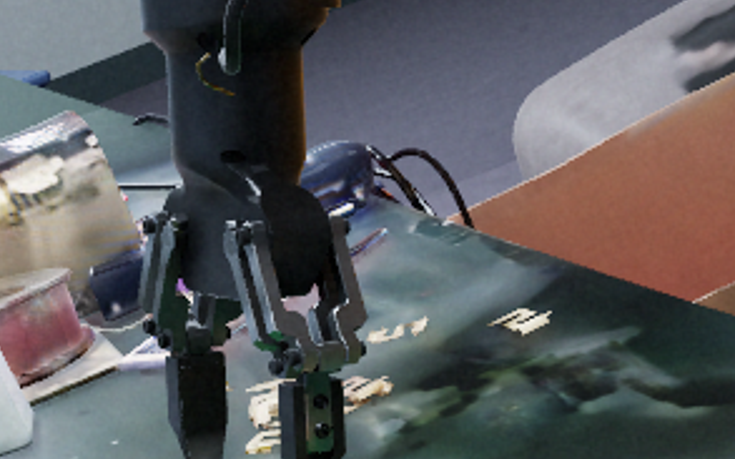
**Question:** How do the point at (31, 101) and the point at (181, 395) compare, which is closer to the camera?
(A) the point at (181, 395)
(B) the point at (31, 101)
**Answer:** (A) the point at (181, 395)

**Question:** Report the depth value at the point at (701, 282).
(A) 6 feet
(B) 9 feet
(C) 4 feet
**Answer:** (A) 6 feet

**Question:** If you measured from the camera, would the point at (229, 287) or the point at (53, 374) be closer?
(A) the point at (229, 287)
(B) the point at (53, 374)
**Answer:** (A) the point at (229, 287)

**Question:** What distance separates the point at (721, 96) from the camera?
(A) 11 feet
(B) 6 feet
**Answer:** (B) 6 feet

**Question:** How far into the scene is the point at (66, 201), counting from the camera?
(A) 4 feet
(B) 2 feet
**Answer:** (A) 4 feet

